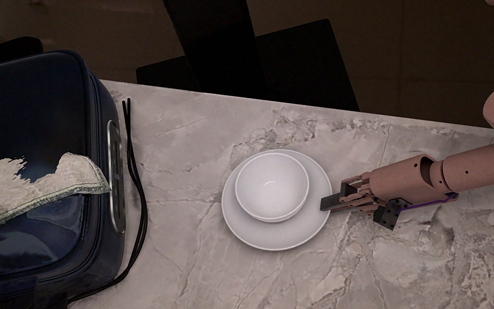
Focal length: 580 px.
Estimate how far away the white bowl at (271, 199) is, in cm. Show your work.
True size ≈ 11.5 cm
Edges: (240, 170), (304, 202)
Size in pixels = √((304 − 240)² + (202 − 170)²) = 72 px
Depth = focal length × true size ÷ size in pixels = 580 × 11.5 ÷ 72 = 92.6 cm
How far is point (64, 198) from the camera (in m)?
0.810
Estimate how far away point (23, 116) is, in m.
0.873
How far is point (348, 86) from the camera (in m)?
1.505
